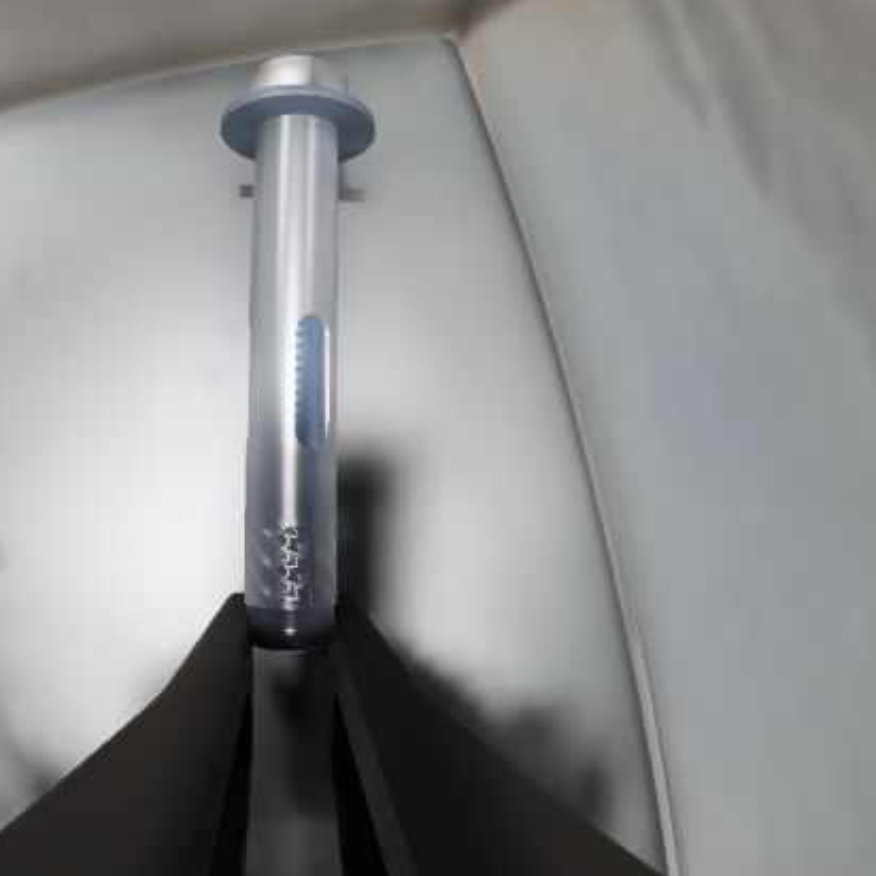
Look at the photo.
pointing at the silver sleeve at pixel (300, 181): required horizontal and vertical move
In cm, please.
0.4 cm right; 6.2 cm up

The silver metal hardware sideways from the fingers: how far in cm?
1.1 cm right

What's the depth of the silver metal hardware in this frame in cm?
about 10.5 cm

